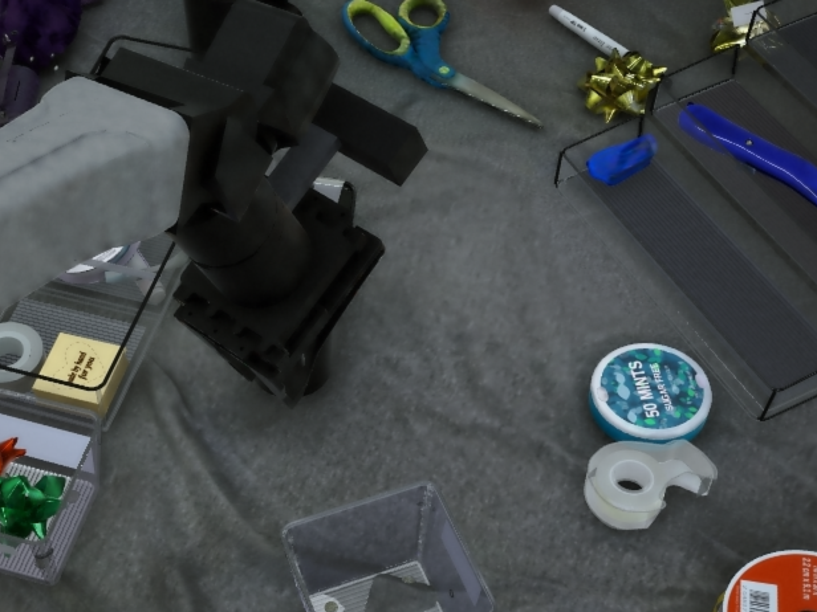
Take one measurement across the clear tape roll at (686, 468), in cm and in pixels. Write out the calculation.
True size ~ 8.0 cm
Edges: (583, 487), (711, 482)
Size in pixels = sqrt((711 - 583)**2 + (487 - 482)**2) = 128 px
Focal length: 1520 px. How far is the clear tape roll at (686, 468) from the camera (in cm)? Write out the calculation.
Distance = focal length * true size / size in pixels = 1520 * 8.0 / 128 = 95.0 cm
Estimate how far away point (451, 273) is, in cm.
110.9
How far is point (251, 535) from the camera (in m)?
0.979
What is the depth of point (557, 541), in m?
0.967
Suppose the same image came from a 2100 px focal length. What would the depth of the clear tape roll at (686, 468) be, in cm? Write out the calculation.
Distance = focal length * true size / size in pixels = 2100 * 8.0 / 128 = 131.2 cm
